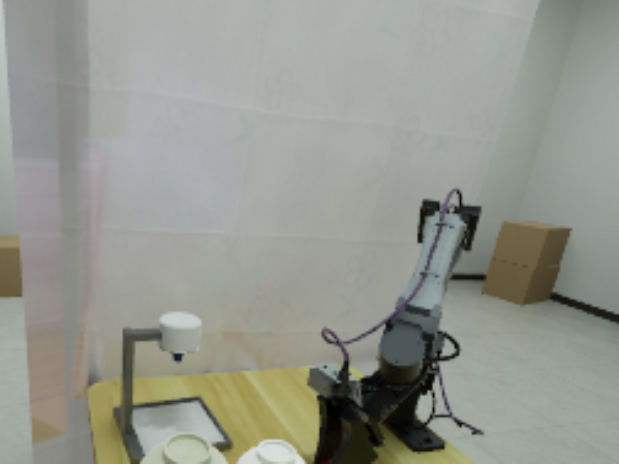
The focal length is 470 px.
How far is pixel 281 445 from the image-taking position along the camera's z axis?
23.91 inches

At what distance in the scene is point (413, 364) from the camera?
61.7 centimetres

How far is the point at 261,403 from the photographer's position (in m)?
0.85

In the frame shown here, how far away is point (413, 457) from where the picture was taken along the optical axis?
0.76 meters

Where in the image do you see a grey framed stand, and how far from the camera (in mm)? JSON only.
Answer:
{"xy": [146, 433], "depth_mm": 672}

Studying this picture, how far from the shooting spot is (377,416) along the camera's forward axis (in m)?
0.65

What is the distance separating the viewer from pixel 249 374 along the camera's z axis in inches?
37.77

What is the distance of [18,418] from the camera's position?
1722mm
